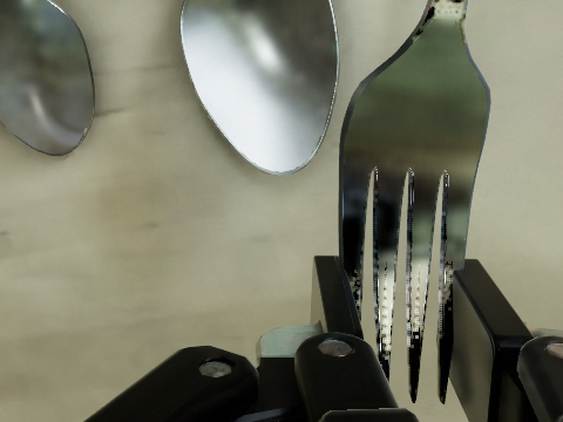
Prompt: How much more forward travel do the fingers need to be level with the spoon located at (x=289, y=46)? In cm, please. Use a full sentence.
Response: To be level with the spoon located at (x=289, y=46), the gripper must still advance 7.1 cm.

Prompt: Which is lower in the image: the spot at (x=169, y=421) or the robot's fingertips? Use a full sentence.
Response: The spot at (x=169, y=421) is lower in the image.

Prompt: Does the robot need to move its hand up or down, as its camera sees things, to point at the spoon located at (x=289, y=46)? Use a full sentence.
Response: The gripper, to aim squarely at the spoon located at (x=289, y=46), must move in the image up.

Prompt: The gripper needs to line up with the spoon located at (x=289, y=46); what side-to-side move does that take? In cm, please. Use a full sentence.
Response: For the fingers to line up with the spoon located at (x=289, y=46), the hand should shift 1.9 cm left.

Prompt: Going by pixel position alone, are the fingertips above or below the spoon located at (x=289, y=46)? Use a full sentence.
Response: The fingertips appear below the spoon located at (x=289, y=46) in the picture.

